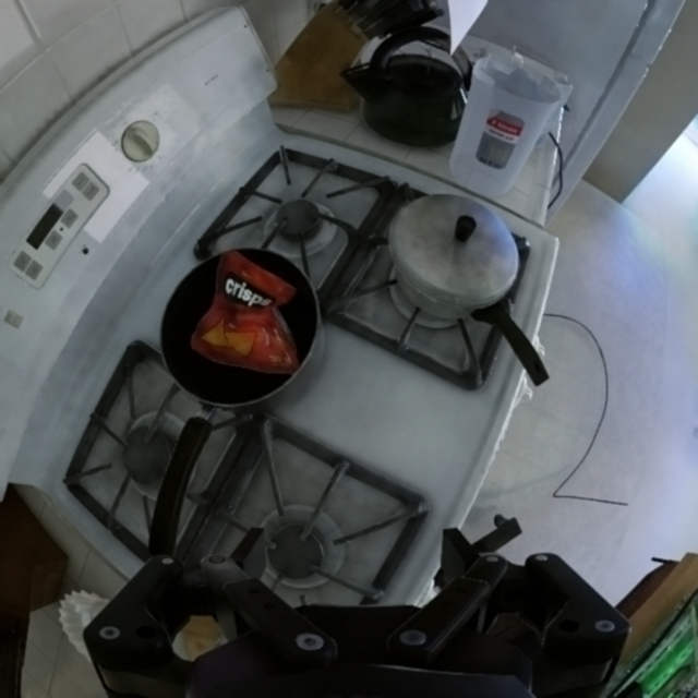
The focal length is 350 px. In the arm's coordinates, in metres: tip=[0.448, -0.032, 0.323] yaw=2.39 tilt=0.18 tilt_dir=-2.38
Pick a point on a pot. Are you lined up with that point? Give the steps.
Pot: pixel (504, 326)
Going straight down, the gripper lands at: (348, 490)
Gap right in the picture: about 0.171 m
Gap up in the picture: about 0.177 m
Picture right, in the arm's axes = (cos(yaw), sin(yaw)) = (cos(2.39), sin(2.39)) = (-0.731, 0.683)
Picture up, in the arm's axes = (-sin(yaw), cos(yaw)) = (-0.683, -0.731)
Move = gap right * picture right + gap up * picture up = 0.171 * (-0.731, 0.683) + 0.177 * (-0.683, -0.731) = (-0.246, -0.013) m
New position = tip + move = (0.448, -0.032) + (-0.246, -0.013) = (0.202, -0.045) m
Distance to move = sqrt((-0.246)^2 + (-0.013)^2) = 0.246 m
Lined up (within 0.02 m)? 0.246 >= 0.02, so no
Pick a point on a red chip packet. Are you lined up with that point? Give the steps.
Red chip packet: pixel (250, 303)
Going straight down, the gripper lands at: (348, 490)
Gap right in the picture: about -0.108 m
Gap up in the picture: about 0.202 m
Picture right, in the arm's axes = (cos(yaw), sin(yaw)) = (cos(2.39), sin(2.39)) = (-0.731, 0.683)
Picture up, in the arm's axes = (-sin(yaw), cos(yaw)) = (-0.683, -0.731)
Move = gap right * picture right + gap up * picture up = -0.108 * (-0.731, 0.683) + 0.202 * (-0.683, -0.731) = (-0.059, -0.221) m
New position = tip + move = (0.448, -0.032) + (-0.059, -0.221) = (0.389, -0.253) m
Distance to move = sqrt((-0.059)^2 + (-0.221)^2) = 0.229 m
Lined up (within 0.02 m)? 0.229 >= 0.02, so no
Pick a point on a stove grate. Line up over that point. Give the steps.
Stove grate: pixel (337, 302)
Going straight down, the gripper lands at: (348, 490)
Gap right in the picture: about -0.014 m
Gap up in the picture: about 0.229 m
Picture right, in the arm's axes = (cos(yaw), sin(yaw)) = (cos(2.39), sin(2.39)) = (-0.731, 0.683)
Picture up, in the arm's axes = (-sin(yaw), cos(yaw)) = (-0.683, -0.731)
Move = gap right * picture right + gap up * picture up = -0.014 * (-0.731, 0.683) + 0.229 * (-0.683, -0.731) = (-0.146, -0.177) m
New position = tip + move = (0.448, -0.032) + (-0.146, -0.177) = (0.302, -0.209) m
Distance to move = sqrt((-0.146)^2 + (-0.177)^2) = 0.229 m
Lined up before moving (within 0.02 m)? 0.229 >= 0.02, so no
